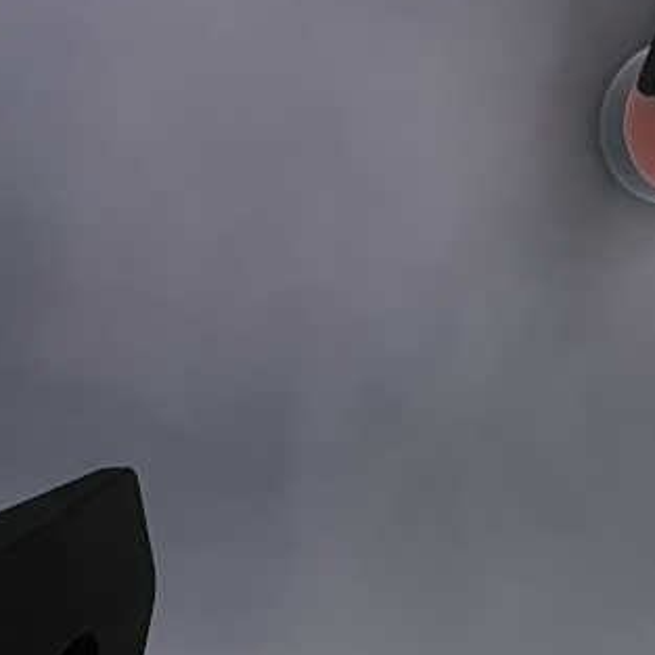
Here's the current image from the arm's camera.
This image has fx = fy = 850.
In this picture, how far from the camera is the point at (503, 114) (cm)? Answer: ~24.4 cm
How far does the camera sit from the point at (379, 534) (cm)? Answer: ~26.3 cm
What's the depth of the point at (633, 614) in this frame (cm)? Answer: ~26.9 cm
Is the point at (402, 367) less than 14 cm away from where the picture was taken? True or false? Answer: false
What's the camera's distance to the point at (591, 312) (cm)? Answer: ~25.3 cm
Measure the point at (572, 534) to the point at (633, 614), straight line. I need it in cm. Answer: ~3.7 cm
